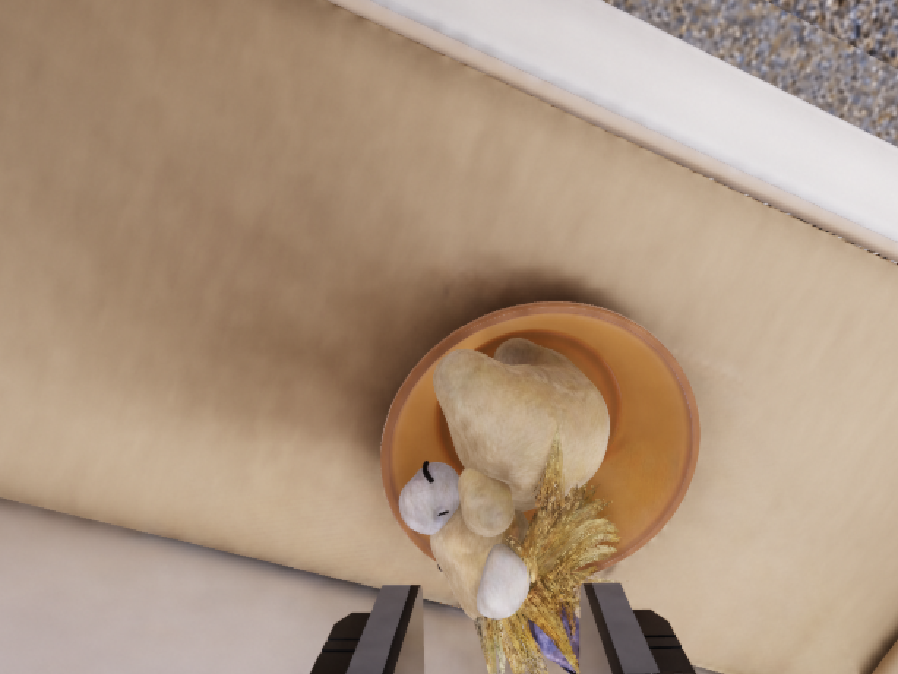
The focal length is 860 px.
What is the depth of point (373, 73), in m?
0.198
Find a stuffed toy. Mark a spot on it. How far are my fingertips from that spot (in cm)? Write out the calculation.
Where the fingertips would meet: at (501, 650), depth ≈ 14.9 cm
Stuffed toy: at (533, 420), depth ≈ 18.3 cm
Ahead = object depth - fingertip depth = 18.3 - 14.9 = 3.4 cm
Right of the fingertips ≈ 0.7 cm
Down from the fingertips ≈ -3.9 cm
Distance = √(ahead² + right² + down²) = √(3.4² + 0.7² + (-3.9)²) = 5.2 cm
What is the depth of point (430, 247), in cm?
21.5
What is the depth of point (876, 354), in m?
0.242
